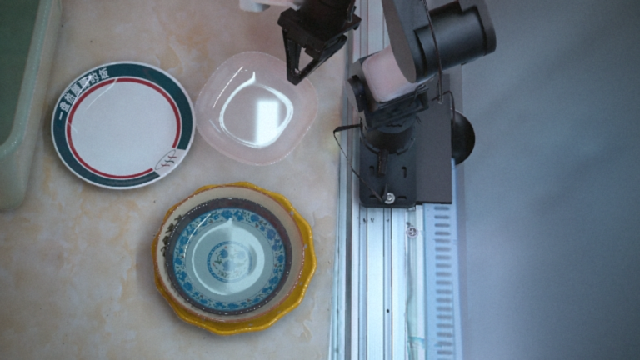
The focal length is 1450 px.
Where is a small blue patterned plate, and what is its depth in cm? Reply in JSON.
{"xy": [247, 265], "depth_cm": 172.6}
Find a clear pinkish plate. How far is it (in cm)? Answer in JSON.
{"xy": [252, 129], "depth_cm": 177.3}
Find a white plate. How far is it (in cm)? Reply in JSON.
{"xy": [125, 126], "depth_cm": 182.2}
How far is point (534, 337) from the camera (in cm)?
172.0
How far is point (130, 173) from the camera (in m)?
1.791
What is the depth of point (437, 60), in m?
1.438
